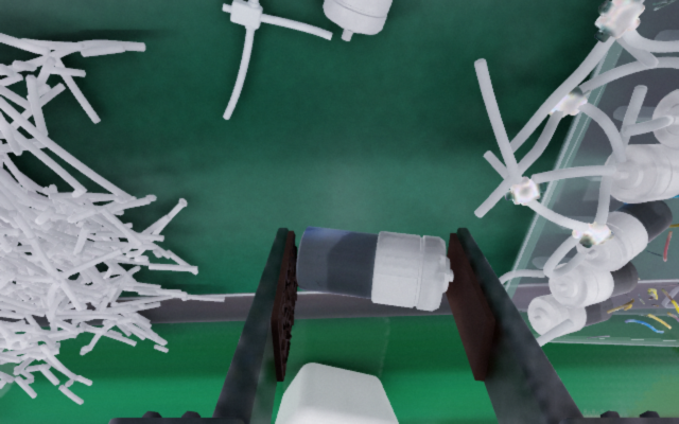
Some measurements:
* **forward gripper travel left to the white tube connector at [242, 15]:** 7.3 centimetres
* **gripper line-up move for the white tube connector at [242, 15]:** 5.6 centimetres to the left, 8.0 centimetres up
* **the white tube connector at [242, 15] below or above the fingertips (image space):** above
